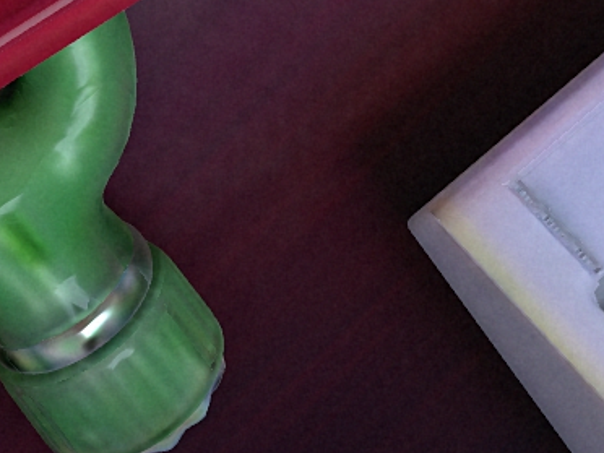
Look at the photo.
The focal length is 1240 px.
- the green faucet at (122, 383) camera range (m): 0.209
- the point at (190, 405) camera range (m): 0.217
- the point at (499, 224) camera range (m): 0.232
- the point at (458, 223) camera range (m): 0.232
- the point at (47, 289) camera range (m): 0.200
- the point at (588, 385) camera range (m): 0.230
